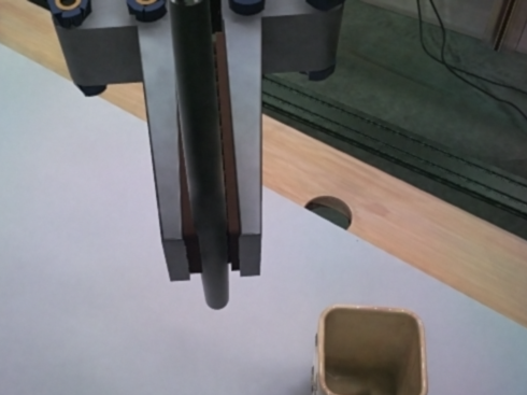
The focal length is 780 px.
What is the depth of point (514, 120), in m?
1.76
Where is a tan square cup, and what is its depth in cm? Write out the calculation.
Pixel: (361, 389)
Opposite edges: (311, 367), (426, 367)
Size in pixels = 426 - 311 = 115 px
True size ≈ 9.2 cm
Distance = focal length · true size / size in pixels = 780 · 9.2 / 115 = 62.4 cm
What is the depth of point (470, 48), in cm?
190.2
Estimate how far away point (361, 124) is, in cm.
174.7
